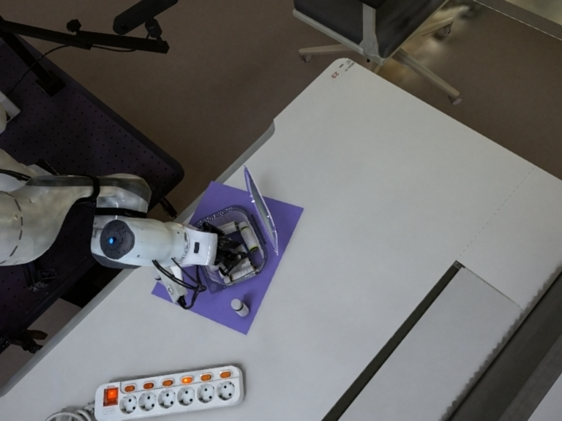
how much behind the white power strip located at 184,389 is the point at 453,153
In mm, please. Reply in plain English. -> Looks like 158 mm.
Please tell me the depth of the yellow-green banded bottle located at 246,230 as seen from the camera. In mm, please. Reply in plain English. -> 1119 mm or so.
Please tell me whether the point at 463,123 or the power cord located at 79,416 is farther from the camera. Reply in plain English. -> Probably the point at 463,123.
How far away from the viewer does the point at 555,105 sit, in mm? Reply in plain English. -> Somewhere near 1967 mm.
